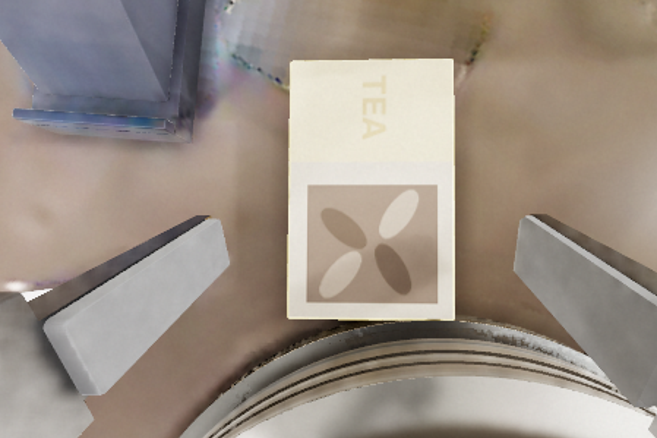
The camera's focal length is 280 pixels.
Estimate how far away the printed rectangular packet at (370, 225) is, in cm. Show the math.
Real size ≈ 8.9 cm
Endpoints: (370, 60), (370, 319)
Size in the image = 319 − 60 = 259 px
Depth = focal length × real size / size in the image = 280 × 8.9 / 259 = 9.6 cm
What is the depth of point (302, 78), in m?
0.099
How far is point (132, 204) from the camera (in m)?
0.122
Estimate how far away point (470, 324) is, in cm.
10.4
